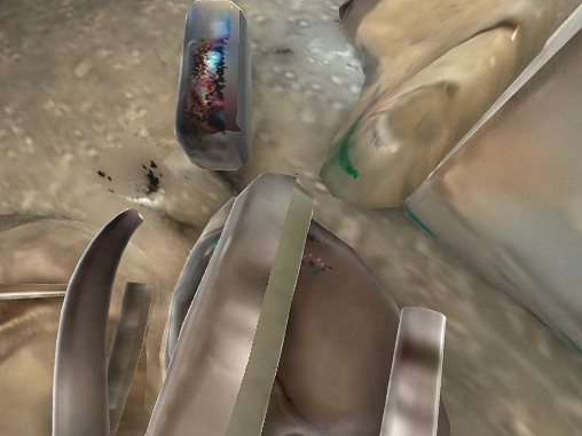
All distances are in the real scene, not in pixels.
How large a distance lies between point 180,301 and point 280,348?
4.4 centimetres

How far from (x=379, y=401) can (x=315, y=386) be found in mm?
28

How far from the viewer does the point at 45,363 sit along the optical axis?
11.5 centimetres

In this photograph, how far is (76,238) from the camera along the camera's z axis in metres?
0.148

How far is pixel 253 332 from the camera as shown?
0.069 meters

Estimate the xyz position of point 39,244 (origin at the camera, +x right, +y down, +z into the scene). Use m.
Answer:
(-0.132, 0.015, 0.139)

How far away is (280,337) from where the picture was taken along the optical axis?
0.237 feet

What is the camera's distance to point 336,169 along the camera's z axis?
0.497 ft

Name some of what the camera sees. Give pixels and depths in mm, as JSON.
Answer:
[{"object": "curved metal strip", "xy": [81, 358], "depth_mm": 84}]

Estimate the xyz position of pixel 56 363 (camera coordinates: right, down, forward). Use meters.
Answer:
(-0.078, 0.049, 0.084)

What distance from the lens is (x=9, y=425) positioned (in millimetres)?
106

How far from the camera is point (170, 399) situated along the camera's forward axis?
65 millimetres

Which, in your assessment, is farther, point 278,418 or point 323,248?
point 323,248

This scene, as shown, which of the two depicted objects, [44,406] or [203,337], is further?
[44,406]

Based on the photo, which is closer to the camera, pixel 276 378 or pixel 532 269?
pixel 276 378

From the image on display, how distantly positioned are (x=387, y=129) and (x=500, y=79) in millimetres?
57

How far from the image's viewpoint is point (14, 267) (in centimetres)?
13.1

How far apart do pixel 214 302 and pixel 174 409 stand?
27mm
